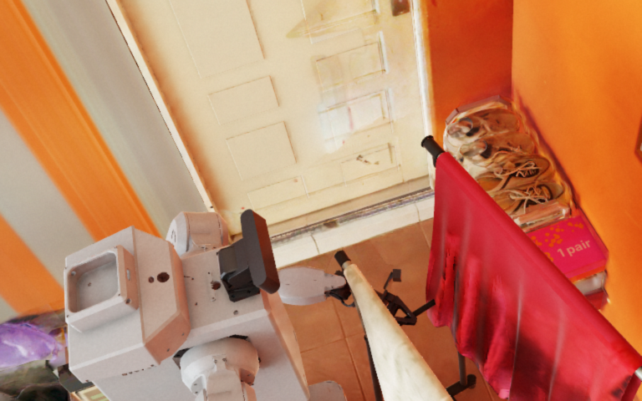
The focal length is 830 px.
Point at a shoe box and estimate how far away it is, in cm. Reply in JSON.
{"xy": [586, 282], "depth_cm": 247.7}
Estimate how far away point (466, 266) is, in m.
1.781
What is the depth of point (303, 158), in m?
2.867
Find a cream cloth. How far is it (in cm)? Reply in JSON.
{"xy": [391, 368], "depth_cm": 181.8}
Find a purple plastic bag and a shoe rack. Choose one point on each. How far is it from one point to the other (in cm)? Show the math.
Purple plastic bag: at (26, 341), depth ≈ 308.0 cm
Shoe rack: at (545, 222), depth ≈ 250.8 cm
Gap across the image ≈ 183.3 cm
Depth gap = 308.0 - 250.8 = 57.2 cm
Distance = √(gap across the image² + depth gap²) = √(183.3² + 57.2²) = 192.0 cm
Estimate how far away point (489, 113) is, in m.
2.699
